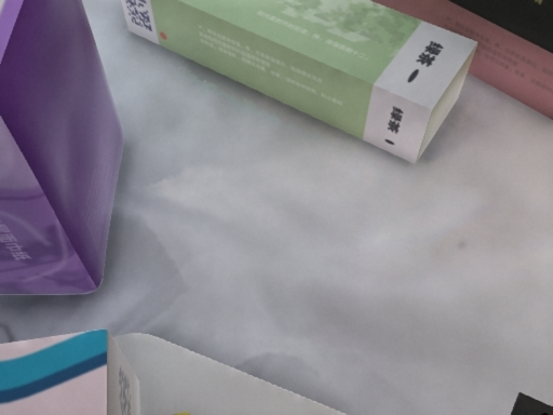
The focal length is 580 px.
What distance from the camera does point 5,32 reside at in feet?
0.547

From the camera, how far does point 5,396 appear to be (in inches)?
4.93

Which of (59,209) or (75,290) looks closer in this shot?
(59,209)

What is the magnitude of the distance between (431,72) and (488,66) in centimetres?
6.2

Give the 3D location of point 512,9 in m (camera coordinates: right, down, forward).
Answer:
(0.114, -0.096, 0.282)

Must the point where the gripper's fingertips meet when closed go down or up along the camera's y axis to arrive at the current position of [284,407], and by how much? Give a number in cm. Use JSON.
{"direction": "down", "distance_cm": 3.9}

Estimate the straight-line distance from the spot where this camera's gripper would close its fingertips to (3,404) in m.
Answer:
0.060

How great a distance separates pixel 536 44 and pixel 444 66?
52mm

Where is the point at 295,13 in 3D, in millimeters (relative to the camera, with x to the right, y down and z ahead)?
(10, -98, 294)

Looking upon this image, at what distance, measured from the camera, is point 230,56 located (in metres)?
0.308

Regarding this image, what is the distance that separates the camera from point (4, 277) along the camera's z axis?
9.04 inches

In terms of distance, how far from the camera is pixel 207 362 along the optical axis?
202 millimetres

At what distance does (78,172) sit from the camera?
0.215m

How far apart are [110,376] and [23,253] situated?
10.4 cm

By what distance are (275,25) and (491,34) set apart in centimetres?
11.2

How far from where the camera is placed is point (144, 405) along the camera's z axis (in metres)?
0.194

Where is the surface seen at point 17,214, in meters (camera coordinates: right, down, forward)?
(-0.086, 0.002, 0.193)

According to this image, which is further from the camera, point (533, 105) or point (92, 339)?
point (533, 105)

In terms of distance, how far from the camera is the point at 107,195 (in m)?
0.255

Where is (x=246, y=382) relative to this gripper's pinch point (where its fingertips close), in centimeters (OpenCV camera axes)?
(-0.2, 3.2, 10.4)

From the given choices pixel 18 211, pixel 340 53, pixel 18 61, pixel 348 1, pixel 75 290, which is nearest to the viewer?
pixel 18 61

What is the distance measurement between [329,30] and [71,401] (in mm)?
218

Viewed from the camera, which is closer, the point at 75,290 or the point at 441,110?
the point at 75,290

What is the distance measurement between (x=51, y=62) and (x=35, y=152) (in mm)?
33

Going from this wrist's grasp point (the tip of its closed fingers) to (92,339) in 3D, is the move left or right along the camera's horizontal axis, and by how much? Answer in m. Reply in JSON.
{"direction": "left", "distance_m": 0.034}

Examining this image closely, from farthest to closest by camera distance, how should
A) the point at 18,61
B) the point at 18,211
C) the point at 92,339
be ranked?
the point at 18,211 → the point at 18,61 → the point at 92,339

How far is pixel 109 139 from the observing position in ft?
0.850
